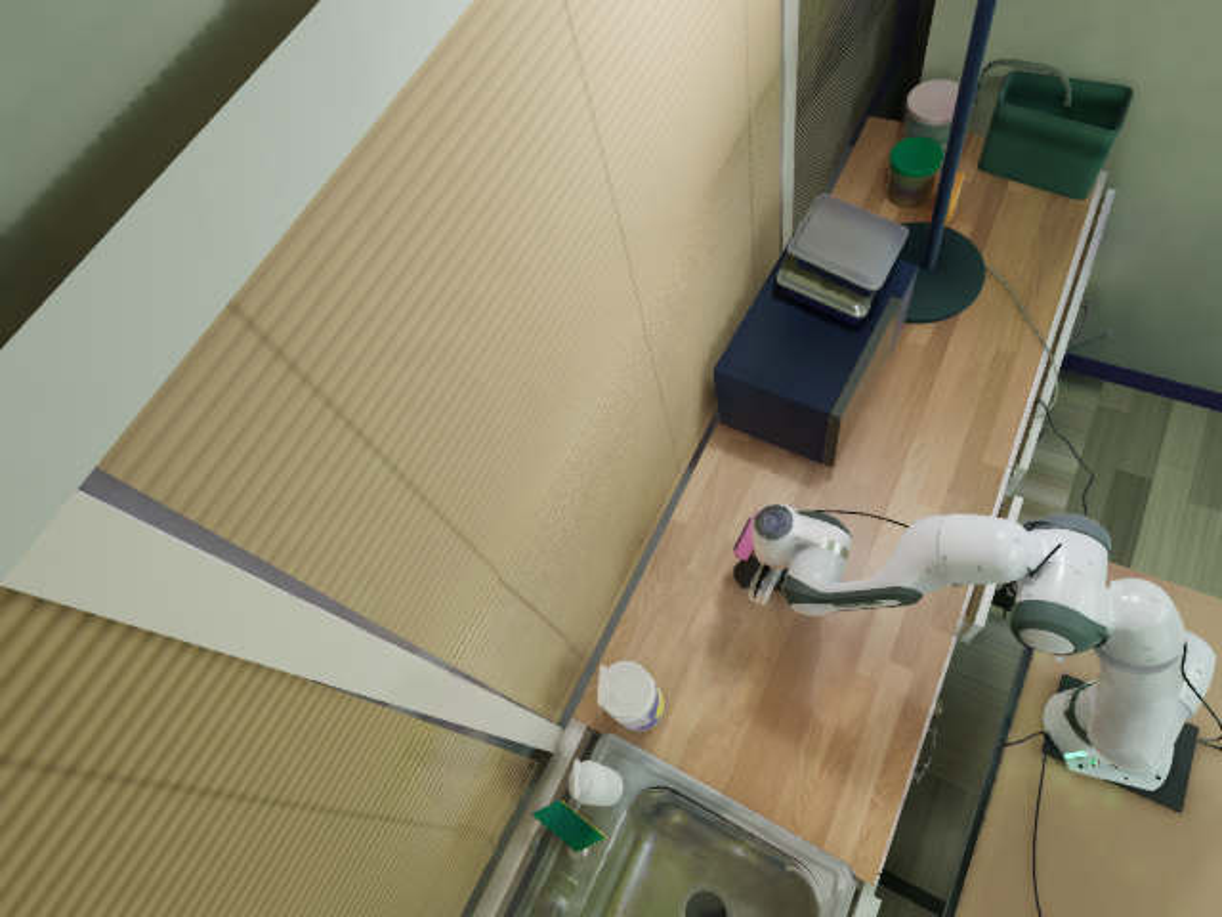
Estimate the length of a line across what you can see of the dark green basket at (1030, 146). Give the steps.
Physical span ≈ 28.3 cm
Edge pixels: (993, 112), (1112, 146)
Apparent span = √((1112 − 993)² + (146 − 112)²) = 124 px
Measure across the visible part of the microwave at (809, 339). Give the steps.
Physical span ≈ 33.9 cm
Edge pixels: (748, 309), (879, 375)
Apparent span = √((879 − 748)² + (375 − 309)²) = 147 px
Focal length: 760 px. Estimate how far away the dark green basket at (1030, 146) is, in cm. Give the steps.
Distance from the camera = focal length × physical span / apparent span = 760 × 28.3 / 124 = 173.5 cm
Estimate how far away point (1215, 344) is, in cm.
233.2
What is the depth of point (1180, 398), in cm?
257.3
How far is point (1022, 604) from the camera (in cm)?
108.5
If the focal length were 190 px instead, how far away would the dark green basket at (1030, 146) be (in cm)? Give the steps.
Distance from the camera = focal length × physical span / apparent span = 190 × 28.3 / 124 = 43.4 cm
